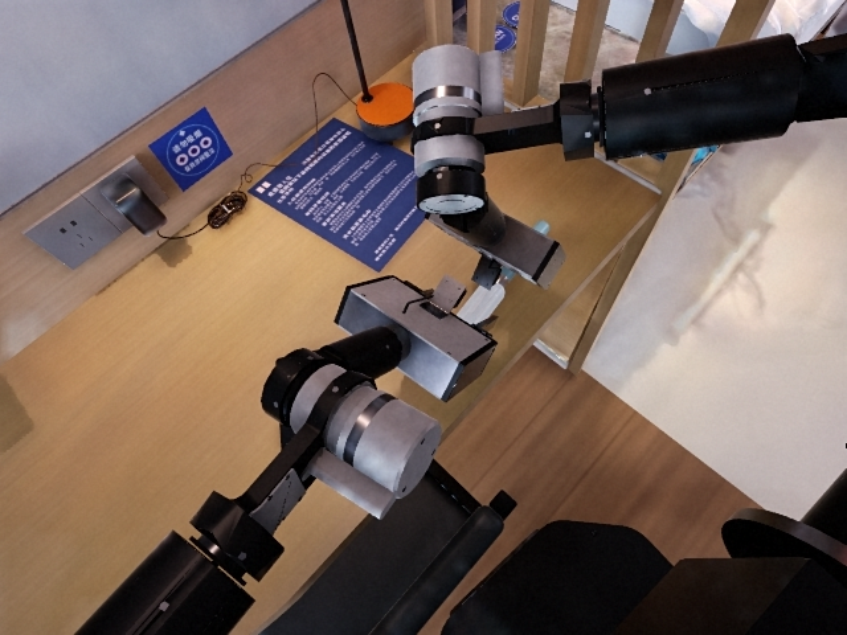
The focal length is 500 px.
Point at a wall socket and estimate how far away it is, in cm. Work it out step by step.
Position in the image: (93, 222)
Endpoints: (78, 191), (113, 240)
Apparent size = sqrt((113 - 78)^2 + (240 - 191)^2) = 60 px
Real size: about 8.6 cm
Distance from the camera = focal length * real size / apparent size = 500 * 8.6 / 60 = 71.7 cm
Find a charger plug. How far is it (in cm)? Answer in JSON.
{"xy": [131, 205], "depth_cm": 65.9}
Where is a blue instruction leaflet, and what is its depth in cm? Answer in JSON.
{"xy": [352, 175], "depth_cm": 81.9}
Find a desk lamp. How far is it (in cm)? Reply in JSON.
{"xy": [384, 119], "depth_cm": 80.9}
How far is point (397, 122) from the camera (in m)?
0.804
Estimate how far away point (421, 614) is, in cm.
51.3
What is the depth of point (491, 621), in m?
0.930
